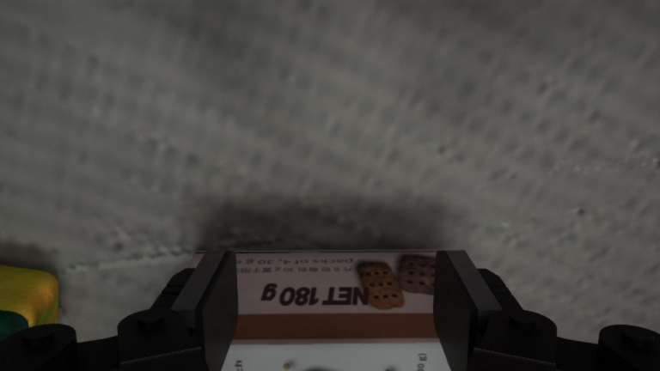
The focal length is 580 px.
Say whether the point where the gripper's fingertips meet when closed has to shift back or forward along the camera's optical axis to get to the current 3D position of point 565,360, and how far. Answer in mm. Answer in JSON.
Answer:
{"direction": "back", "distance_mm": 46}

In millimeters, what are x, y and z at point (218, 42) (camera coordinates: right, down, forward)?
(-36, -46, 186)

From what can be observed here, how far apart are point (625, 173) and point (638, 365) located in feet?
0.434

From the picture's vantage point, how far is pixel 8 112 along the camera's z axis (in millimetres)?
196

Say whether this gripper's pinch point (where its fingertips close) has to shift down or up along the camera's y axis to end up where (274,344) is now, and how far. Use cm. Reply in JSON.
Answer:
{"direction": "down", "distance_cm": 2.1}

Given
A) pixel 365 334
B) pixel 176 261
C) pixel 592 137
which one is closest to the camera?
pixel 365 334

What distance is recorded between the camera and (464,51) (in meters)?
0.188

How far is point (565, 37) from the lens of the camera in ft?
0.612

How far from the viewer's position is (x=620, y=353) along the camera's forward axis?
0.098m

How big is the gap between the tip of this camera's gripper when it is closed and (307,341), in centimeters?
3.4

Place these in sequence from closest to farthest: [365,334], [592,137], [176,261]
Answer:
[365,334]
[592,137]
[176,261]

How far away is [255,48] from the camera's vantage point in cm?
18.7

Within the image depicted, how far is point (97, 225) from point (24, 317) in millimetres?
40

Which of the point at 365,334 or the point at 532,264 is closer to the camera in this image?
the point at 365,334

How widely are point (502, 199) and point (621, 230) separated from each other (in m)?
0.049

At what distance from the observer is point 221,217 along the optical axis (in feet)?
0.707

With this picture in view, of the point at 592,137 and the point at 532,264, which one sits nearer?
the point at 592,137

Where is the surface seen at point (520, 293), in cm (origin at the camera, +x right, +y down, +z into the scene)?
(7.7, 4.3, 23.3)

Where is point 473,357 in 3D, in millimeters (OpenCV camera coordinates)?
(22, 26, 87)

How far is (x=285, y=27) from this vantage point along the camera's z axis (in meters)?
0.184

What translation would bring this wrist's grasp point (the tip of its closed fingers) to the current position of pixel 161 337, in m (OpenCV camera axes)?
(-0.032, 0.000, -0.048)

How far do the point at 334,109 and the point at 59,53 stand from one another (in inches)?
3.58

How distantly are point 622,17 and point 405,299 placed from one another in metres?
0.114

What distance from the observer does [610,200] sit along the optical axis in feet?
0.703

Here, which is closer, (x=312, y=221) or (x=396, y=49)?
(x=396, y=49)

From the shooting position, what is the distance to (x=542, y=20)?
184mm

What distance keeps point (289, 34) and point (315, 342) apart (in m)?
0.097
